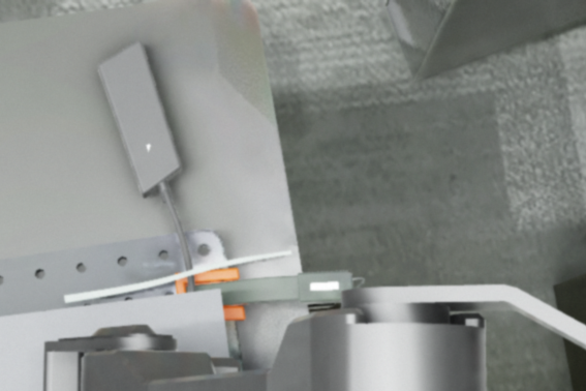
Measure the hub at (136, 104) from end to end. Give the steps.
Physical size ≈ 8.6 cm
Endpoints: (118, 51), (162, 181)
Apparent size = √((162 - 118)² + (181 - 51)²) = 137 px
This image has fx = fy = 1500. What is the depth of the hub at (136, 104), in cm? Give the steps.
Depth = focal length · physical size / apparent size = 1500 · 8.6 / 137 = 94.2 cm
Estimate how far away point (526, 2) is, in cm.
160.5
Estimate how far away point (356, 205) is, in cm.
173.3
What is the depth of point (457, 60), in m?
1.735
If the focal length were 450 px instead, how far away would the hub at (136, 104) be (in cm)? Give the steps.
Depth = focal length · physical size / apparent size = 450 · 8.6 / 137 = 28.2 cm
